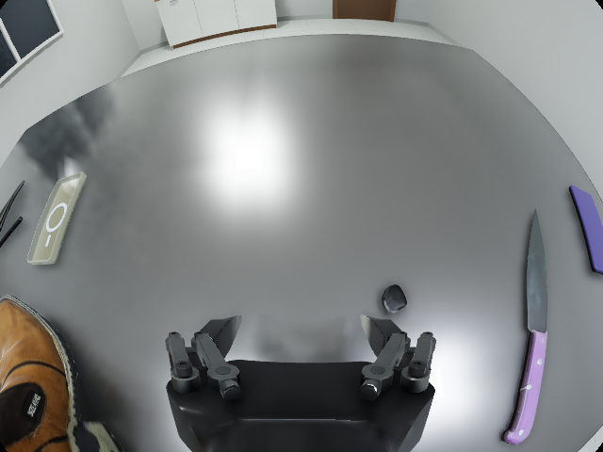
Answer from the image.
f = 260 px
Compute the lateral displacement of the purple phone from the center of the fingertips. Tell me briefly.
16.9 in right, roughly.
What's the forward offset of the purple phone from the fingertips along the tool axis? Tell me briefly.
0.9 in in the pointing direction.
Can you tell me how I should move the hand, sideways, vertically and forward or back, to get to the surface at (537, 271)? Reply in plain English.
10.3 in right, 0.7 in up and 0.4 in forward to reach the surface at (537, 271).
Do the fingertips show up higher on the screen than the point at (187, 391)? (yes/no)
Yes.
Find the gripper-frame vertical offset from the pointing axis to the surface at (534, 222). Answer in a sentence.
In the tool frame, the vertical correction needed to align with the surface at (534, 222) is 2.9 in up.
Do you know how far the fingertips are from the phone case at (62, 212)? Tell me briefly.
Approximately 15.4 in.
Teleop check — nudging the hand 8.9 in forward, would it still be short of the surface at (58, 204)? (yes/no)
No.
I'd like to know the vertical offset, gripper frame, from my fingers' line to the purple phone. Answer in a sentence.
That's 2.6 in up, gripper frame.
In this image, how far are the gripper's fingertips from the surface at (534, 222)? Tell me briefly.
Approximately 11.9 in.
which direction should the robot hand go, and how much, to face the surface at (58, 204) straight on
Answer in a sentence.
Correction is 15.5 in left and 4.1 in up.
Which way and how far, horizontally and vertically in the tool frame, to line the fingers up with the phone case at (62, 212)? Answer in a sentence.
The alignment correction needed for the phone case at (62, 212) in the tool frame is 14.6 in left and 3.6 in up.
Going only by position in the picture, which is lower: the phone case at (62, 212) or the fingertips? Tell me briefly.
The fingertips are lower in the picture.
